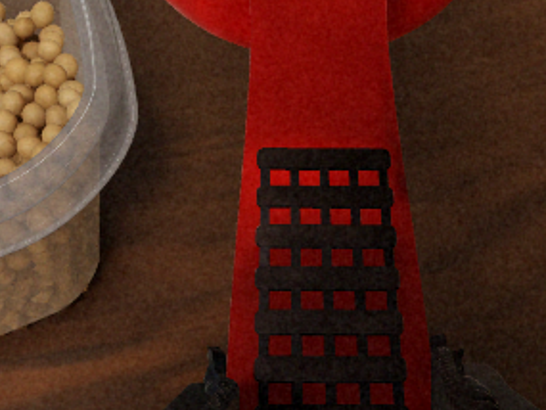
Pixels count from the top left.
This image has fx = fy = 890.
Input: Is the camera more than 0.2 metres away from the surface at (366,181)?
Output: No.
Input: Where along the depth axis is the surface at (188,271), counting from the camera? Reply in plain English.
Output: Roughly 0.26 metres from the viewpoint.
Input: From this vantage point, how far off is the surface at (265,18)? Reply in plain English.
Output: Looks like 0.12 metres.
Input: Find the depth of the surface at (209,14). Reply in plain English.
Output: It's about 0.14 metres away.
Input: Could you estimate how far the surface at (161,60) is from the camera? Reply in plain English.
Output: Maybe 0.32 metres.
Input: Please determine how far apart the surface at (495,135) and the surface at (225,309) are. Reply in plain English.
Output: Approximately 0.11 metres.
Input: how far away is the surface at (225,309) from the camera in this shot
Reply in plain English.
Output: Roughly 0.26 metres.
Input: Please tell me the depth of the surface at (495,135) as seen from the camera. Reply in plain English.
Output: Depth: 0.29 metres.
